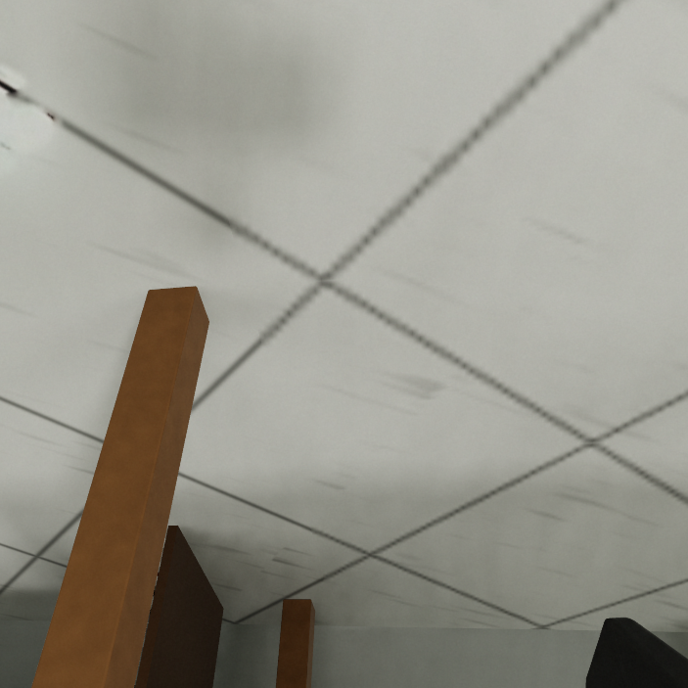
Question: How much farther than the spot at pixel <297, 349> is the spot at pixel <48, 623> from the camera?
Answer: About 58.7 centimeters further away.

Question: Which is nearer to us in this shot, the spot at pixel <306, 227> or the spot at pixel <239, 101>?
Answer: The spot at pixel <239, 101> is in front.

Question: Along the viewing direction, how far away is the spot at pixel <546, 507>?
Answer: It's about 95.5 centimeters away.

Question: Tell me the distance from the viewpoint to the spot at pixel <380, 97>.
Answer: I'd say 54.4 centimeters.

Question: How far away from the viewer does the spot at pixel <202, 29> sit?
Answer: Approximately 50.8 centimeters.

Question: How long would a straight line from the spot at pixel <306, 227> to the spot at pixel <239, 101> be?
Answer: Estimated: 12.5 centimeters.

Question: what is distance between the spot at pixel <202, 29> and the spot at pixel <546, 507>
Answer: Roughly 72.4 centimeters in a straight line.

